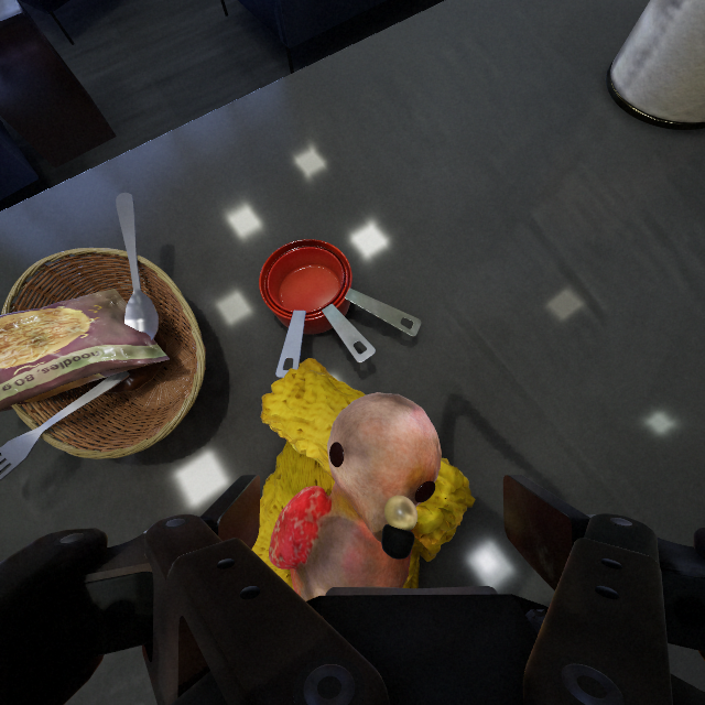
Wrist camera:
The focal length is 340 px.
* **the measuring cup at column 334, row 315 left-right relation to gripper:** left
* **sideways offset of the snack packet at column 36, row 361 from fingertips:** 27.7 cm to the left
* **the measuring cup at column 334, row 315 vert. offset from the tool axis, wrist cam:** 9.6 cm up
* **the steel spoon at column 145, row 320 depth value:** 32.5 cm
* **the pink plush toy at column 320, row 548 left or right of hand:** left
* **nearest to tool tip (the point at column 51, row 273 vs the steel fork):** the steel fork
* **the point at column 556, row 194 from gripper fingertips:** 44.7 cm
